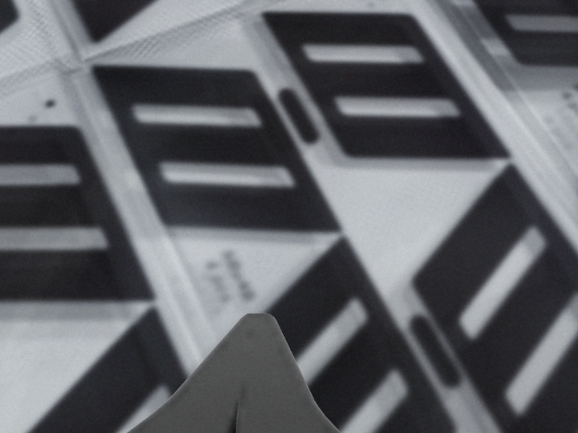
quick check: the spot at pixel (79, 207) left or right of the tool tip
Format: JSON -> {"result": "left"}
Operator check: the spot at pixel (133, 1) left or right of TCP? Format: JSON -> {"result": "left"}
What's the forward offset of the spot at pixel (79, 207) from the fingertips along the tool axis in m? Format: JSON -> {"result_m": 0.098}
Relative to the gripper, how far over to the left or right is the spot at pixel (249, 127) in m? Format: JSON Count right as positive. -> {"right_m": -0.010}
